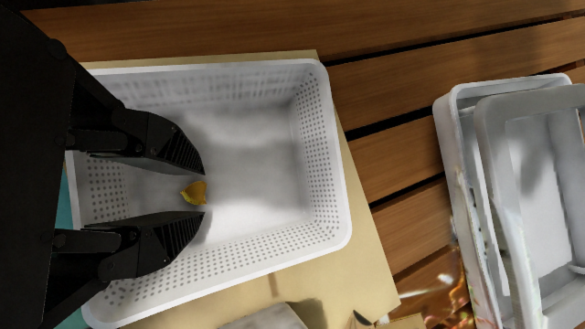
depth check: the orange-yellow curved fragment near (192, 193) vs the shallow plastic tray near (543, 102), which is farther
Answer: The shallow plastic tray is more distant.
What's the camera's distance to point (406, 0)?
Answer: Around 27.8 cm.
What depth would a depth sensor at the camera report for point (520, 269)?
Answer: Roughly 22.8 cm from the viewpoint.
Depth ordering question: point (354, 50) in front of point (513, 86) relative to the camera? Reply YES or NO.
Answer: YES
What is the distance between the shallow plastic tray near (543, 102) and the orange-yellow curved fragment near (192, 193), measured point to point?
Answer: Estimated: 34.5 cm.
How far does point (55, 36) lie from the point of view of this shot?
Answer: 17.3 cm from the camera.
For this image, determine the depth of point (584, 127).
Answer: It's 28.5 cm away.
